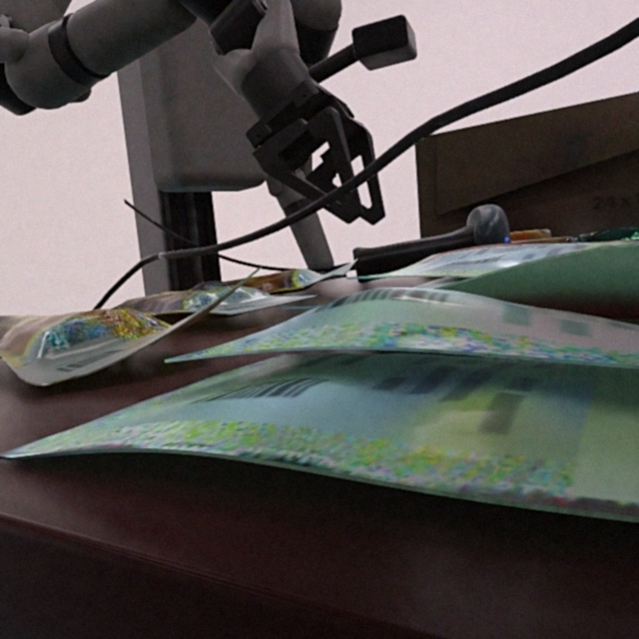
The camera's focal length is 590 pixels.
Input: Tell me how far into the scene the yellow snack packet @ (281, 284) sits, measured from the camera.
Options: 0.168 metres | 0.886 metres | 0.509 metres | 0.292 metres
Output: 0.509 metres
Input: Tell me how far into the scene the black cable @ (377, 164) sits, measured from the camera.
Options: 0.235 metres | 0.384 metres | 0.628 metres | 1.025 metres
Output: 0.235 metres
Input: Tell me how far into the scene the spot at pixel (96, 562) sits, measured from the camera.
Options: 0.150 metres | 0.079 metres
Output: 0.079 metres
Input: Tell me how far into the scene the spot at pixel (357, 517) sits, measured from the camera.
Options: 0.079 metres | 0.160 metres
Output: 0.079 metres
